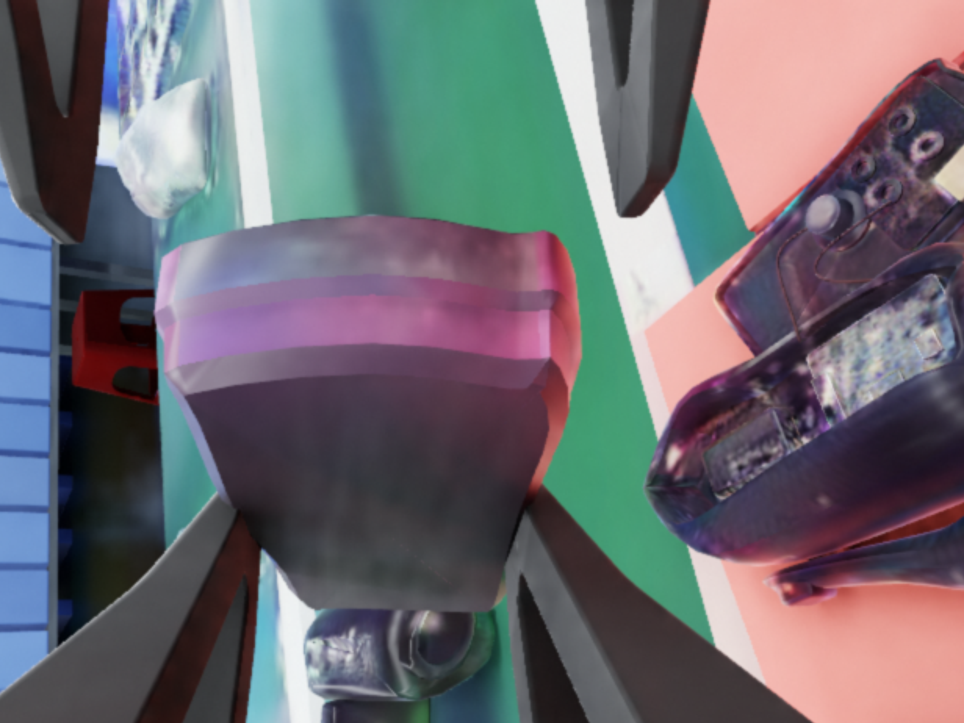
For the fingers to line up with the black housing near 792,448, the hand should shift 11.2 centimeters to the right.
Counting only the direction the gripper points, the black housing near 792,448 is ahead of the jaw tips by 8.7 centimeters.
